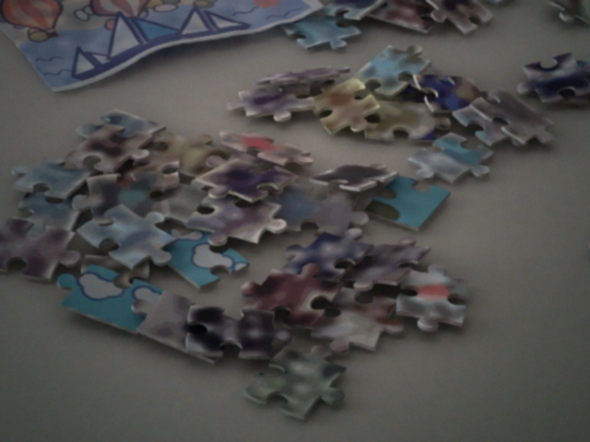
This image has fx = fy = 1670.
i need the depth for the spot at pixel column 200, row 289
It's roughly 403 mm from the lens.
How far is the spot at pixel column 485, row 314 from me, looking through this camera?
I'd say 398 mm.
Seen from the camera, which is farther off, the spot at pixel column 64, row 65 or the spot at pixel column 265, row 389?
The spot at pixel column 64, row 65 is the farther one.
What's the difference between how far the spot at pixel column 19, row 59 is and how far the spot at pixel column 234, row 302 is from the camera?
Approximately 95 mm.
